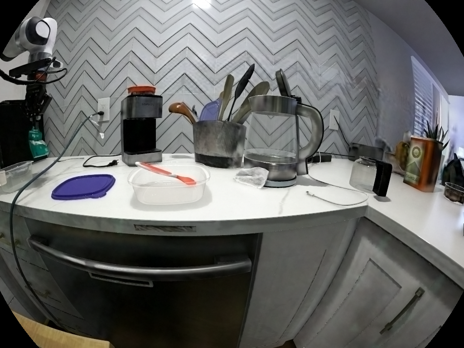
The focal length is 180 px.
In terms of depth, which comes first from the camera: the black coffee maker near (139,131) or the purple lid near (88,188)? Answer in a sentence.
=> Of the black coffee maker near (139,131) and the purple lid near (88,188), the camera is closer to the purple lid.
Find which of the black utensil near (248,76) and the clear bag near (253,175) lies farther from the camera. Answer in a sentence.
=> For the black utensil near (248,76) versus the clear bag near (253,175), the deeper object is the black utensil.
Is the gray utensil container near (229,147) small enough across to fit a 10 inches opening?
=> Yes.
